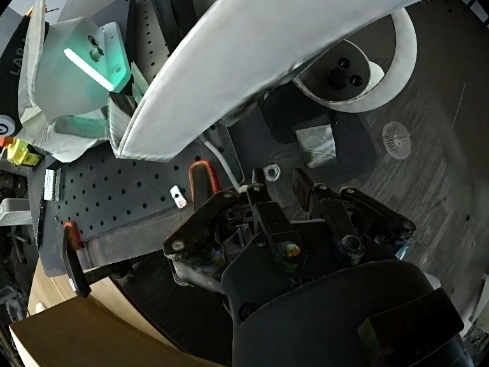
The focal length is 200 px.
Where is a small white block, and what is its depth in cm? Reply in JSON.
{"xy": [180, 204], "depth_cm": 19.9}
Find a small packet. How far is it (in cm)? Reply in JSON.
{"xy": [312, 148], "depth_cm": 20.4}
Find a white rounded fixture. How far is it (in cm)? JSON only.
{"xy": [357, 91], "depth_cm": 12.8}
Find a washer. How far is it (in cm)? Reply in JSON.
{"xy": [270, 178], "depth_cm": 20.7}
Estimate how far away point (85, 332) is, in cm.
25.7
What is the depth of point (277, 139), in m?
0.21
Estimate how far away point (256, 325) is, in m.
0.04
